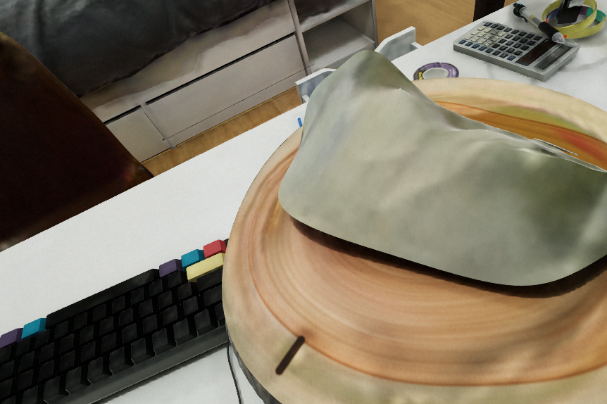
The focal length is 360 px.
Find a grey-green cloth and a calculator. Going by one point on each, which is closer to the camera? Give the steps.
Grey-green cloth: pixel (486, 225), depth ≈ 21.9 cm
Calculator: pixel (501, 39), depth ≈ 47.9 cm
Compare the depths: 21.9 < 47.9
Closer to the camera: grey-green cloth
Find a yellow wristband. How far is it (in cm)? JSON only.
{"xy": [585, 24], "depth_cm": 44.6}
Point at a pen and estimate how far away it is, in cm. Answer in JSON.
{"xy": [542, 27], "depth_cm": 46.2}
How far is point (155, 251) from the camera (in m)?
0.406
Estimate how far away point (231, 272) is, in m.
0.291
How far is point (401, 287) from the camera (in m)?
0.246
